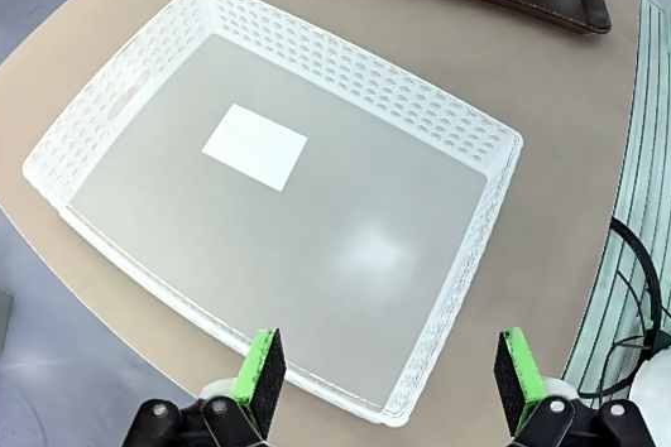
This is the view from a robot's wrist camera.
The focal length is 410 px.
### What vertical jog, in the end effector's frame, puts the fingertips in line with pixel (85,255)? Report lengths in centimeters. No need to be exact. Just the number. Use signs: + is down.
2

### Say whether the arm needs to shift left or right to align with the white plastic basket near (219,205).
left

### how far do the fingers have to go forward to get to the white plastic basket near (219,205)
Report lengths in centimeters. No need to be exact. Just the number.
5

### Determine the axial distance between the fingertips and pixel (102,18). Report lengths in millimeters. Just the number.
214

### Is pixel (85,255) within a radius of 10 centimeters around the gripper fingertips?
Nope

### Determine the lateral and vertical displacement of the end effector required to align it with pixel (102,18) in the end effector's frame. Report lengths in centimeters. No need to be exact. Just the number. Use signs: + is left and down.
29, -16

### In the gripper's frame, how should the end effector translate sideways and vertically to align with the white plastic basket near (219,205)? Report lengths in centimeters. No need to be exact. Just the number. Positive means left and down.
9, -3

